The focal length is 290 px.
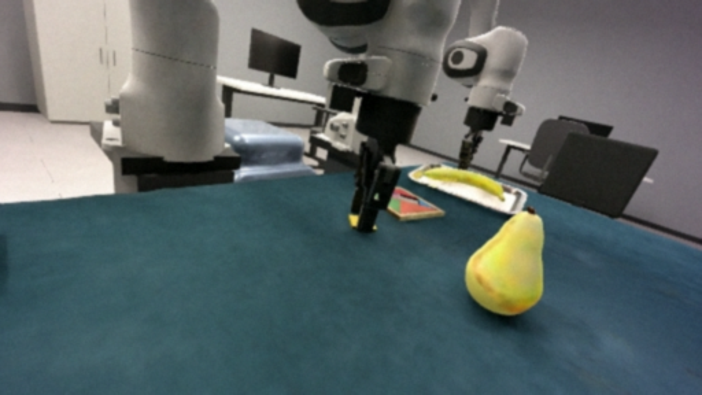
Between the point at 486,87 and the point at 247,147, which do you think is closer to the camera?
the point at 247,147

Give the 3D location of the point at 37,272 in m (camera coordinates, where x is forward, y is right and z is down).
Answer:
(0.212, -0.229, 0.055)

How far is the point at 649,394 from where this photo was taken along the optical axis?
23.8cm

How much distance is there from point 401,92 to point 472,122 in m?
0.482

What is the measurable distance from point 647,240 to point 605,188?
1245 millimetres

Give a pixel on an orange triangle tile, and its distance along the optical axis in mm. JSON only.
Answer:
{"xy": [417, 209], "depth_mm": 507}

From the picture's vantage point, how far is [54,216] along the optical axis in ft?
0.906

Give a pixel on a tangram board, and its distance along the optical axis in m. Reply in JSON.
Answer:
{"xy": [391, 213], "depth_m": 0.472}

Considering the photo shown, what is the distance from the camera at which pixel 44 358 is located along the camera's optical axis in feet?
0.524

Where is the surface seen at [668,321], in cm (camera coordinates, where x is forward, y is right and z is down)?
(35.7, 39.2, 15.3)

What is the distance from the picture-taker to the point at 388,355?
21.4 cm

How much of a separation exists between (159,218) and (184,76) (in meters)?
0.215

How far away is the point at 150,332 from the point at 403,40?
327mm

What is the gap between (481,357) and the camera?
234mm

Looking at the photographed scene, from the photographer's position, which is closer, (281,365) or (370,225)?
(281,365)

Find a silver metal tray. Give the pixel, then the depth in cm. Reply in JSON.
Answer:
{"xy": [458, 191], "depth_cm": 69.6}

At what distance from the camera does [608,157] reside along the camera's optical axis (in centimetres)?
165.6

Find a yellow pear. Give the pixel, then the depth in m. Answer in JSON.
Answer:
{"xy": [507, 281], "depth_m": 0.263}

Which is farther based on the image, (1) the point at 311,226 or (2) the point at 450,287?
(1) the point at 311,226

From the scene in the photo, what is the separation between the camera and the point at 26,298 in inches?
7.52

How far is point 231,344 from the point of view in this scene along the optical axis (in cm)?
19.3

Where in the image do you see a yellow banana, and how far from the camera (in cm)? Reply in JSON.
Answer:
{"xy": [486, 183], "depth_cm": 69.9}
